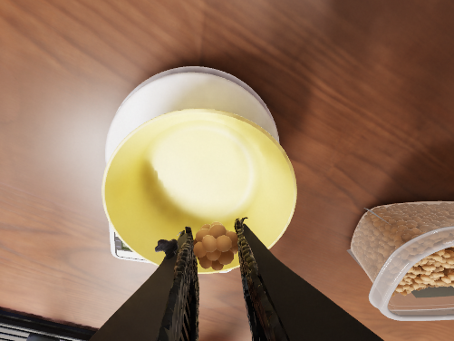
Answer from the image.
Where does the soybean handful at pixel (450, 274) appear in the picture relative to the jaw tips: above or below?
below

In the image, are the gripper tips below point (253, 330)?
no

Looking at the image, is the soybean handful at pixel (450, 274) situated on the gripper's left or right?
right

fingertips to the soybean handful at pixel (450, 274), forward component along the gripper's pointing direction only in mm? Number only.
58

